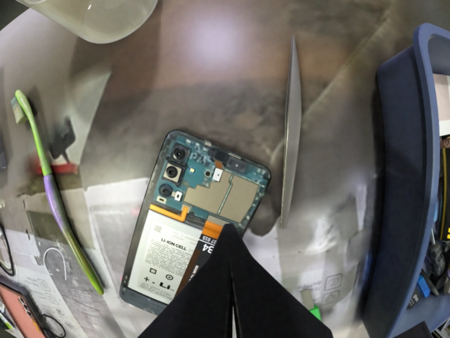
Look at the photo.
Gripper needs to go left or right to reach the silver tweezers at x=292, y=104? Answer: right
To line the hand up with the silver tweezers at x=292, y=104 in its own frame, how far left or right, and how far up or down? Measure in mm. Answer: right by 41, up by 55
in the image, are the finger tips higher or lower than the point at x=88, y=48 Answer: Lower.
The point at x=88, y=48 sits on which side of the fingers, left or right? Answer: left
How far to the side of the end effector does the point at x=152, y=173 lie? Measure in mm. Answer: left by 50
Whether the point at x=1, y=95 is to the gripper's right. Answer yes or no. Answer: No.
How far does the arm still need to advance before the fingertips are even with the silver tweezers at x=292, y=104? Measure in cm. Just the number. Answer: 5.1
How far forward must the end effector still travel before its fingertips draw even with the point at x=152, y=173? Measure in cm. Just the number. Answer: 4.1
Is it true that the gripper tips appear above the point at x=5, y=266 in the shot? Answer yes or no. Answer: Yes.
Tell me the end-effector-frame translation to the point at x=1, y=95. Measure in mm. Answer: left by 235, up by 86, forward by 73
